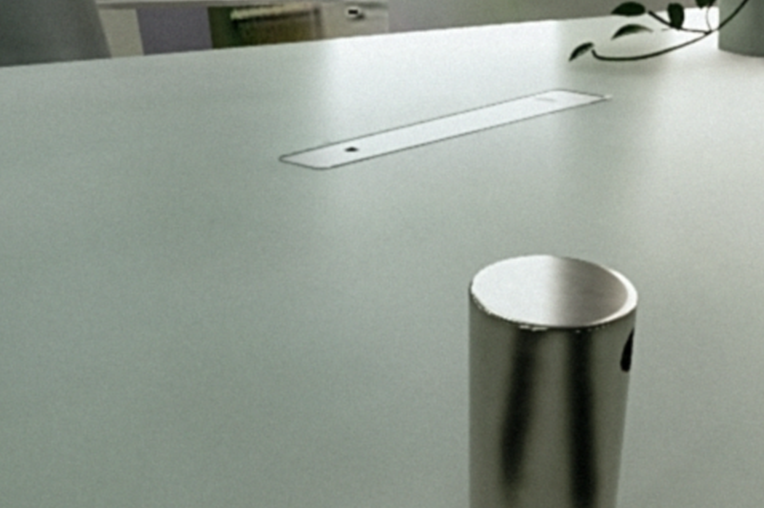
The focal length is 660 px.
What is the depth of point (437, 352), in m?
0.182
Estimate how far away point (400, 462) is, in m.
0.141
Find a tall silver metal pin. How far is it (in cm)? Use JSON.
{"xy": [534, 435], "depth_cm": 7.0}
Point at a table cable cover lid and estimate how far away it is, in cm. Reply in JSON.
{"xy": [528, 112], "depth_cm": 48.9}
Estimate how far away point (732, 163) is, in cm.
36.3
